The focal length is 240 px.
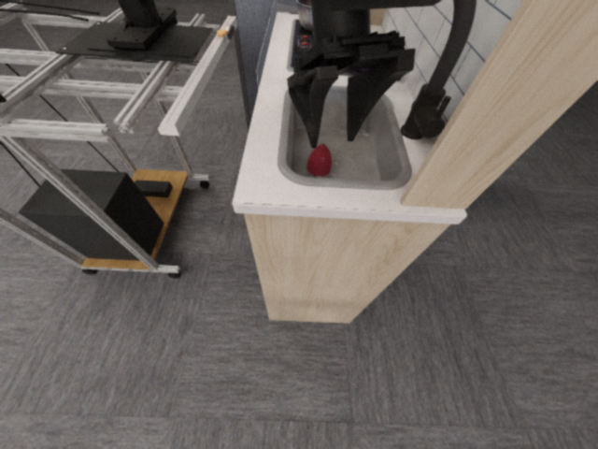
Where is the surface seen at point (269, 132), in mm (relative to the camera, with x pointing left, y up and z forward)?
(44, 137, 358)

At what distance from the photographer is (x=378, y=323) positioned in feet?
2.715

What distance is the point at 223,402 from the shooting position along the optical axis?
2.251 ft

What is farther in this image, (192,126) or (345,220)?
(192,126)

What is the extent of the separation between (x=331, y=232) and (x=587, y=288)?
125.5 centimetres

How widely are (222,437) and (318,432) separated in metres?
0.258

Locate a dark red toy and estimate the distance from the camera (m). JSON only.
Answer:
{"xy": [318, 160], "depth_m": 0.382}

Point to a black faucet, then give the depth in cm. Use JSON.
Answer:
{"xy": [435, 123], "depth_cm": 31.0}

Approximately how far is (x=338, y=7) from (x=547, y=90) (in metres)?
0.163

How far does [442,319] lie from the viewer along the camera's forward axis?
33.26 inches

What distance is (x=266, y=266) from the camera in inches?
17.56

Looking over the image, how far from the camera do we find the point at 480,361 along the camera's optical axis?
776 millimetres

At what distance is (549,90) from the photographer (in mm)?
175

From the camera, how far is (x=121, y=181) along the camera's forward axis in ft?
2.204

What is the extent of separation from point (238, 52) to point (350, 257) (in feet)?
2.595

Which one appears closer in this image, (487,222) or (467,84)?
(467,84)

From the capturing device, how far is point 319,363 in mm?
752

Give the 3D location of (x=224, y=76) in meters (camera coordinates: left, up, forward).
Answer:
(0.533, 1.063, 1.723)

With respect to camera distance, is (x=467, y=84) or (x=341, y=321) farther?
(x=341, y=321)
